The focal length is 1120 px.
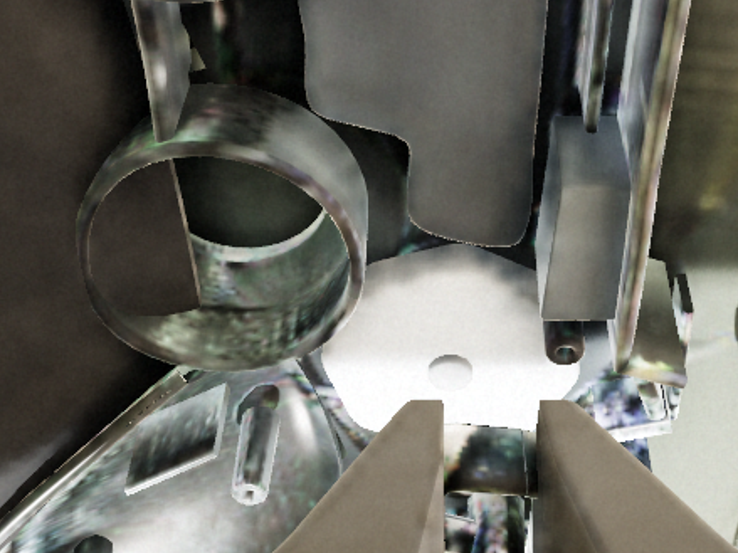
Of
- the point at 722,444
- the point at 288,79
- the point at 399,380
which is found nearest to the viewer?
the point at 288,79

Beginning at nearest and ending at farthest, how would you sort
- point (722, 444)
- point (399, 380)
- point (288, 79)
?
point (288, 79)
point (399, 380)
point (722, 444)

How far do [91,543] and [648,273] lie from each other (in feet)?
0.250

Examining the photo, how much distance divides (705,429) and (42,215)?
9.5 centimetres

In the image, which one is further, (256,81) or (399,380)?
(399,380)

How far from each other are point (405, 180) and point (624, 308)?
0.091ft

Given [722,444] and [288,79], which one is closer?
[288,79]

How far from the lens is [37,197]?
110 millimetres

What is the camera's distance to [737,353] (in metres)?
0.145

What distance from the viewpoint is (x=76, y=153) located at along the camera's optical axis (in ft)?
0.362

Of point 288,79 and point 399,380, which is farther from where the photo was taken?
point 399,380

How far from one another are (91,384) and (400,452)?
0.061 metres

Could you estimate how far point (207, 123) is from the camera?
11.0 cm

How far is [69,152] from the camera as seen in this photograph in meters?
0.110

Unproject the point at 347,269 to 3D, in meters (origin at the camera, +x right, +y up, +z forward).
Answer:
(-0.002, 0.001, 0.123)

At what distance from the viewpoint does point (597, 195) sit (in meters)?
0.106

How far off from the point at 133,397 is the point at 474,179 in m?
0.048

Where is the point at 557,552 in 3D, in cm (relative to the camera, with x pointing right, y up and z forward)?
(1.2, -1.8, 7.3)

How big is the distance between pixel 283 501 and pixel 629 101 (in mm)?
73

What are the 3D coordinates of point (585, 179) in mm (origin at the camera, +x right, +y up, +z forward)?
(21, 9, 107)

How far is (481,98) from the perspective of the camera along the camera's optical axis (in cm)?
10.7

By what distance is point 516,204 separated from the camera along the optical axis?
11.5 cm

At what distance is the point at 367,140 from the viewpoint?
0.119 meters
